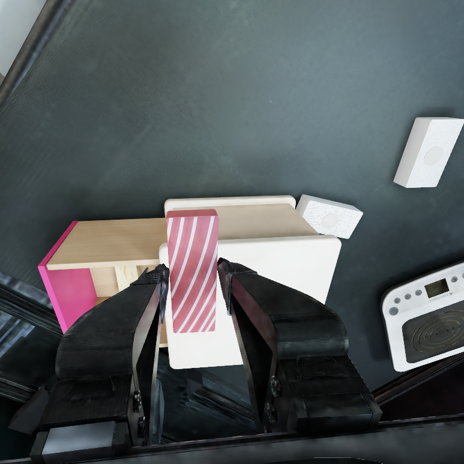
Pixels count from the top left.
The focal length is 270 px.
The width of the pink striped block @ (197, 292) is 0.025 metres.
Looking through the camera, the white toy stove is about 0.383 metres away.
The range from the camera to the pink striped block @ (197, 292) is 0.146 metres.
